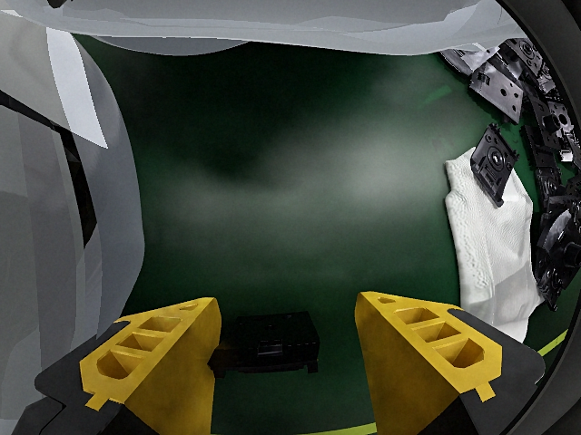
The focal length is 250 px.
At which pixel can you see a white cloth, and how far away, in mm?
(500,264), 122 mm

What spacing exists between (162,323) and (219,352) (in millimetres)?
23

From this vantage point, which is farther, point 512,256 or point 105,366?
point 512,256

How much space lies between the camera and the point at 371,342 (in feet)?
0.24

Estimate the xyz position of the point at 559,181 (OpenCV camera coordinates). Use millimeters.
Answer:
(260, -35, 141)

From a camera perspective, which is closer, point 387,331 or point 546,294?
point 387,331

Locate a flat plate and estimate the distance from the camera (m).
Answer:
(498,82), 0.133 m

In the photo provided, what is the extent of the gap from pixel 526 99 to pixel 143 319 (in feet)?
1.02

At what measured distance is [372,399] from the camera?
0.229 feet

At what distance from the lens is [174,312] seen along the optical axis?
0.237 feet

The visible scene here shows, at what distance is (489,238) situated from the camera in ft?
0.41

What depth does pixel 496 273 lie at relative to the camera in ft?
0.40

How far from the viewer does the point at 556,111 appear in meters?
0.14

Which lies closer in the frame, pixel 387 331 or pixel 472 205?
pixel 387 331

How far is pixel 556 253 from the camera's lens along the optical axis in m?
0.11

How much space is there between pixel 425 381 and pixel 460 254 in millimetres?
114

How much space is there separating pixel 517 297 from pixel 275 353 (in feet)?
0.52

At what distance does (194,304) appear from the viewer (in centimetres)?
8.1

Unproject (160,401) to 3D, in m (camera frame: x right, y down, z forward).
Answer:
(-0.029, 0.041, 0.041)
